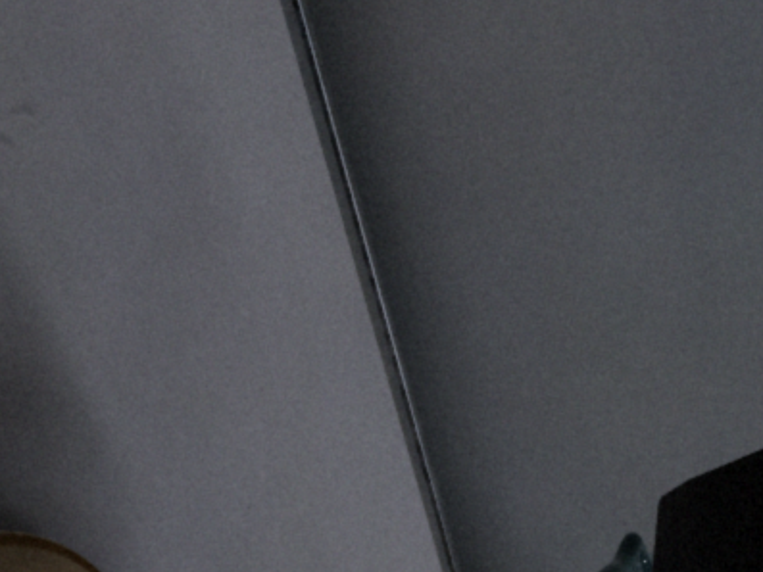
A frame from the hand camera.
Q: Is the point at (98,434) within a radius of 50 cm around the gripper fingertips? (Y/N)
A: Y
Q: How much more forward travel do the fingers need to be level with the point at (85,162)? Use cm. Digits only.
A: 31.6
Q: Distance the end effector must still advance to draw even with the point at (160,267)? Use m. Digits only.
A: 0.343
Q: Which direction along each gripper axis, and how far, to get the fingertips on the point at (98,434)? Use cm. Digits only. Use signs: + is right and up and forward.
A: (-12.2, -16.4, 28.4)
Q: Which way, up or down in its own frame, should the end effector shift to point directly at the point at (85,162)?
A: down
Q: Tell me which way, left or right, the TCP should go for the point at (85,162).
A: left
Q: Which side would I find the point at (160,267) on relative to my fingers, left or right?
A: left
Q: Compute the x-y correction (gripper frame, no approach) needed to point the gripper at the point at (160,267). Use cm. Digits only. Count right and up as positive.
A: (-10.2, -10.1)
